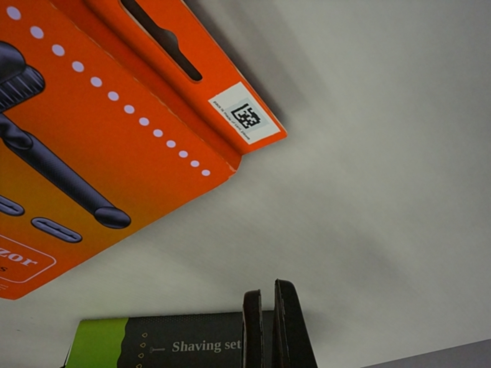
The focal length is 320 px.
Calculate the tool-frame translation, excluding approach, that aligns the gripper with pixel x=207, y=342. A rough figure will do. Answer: Left 4 cm / down 15 cm.
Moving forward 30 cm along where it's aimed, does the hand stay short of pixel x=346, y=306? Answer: No.
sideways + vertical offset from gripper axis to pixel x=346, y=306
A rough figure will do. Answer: Right 8 cm / down 14 cm.
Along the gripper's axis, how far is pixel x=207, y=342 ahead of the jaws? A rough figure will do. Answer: 10 cm.
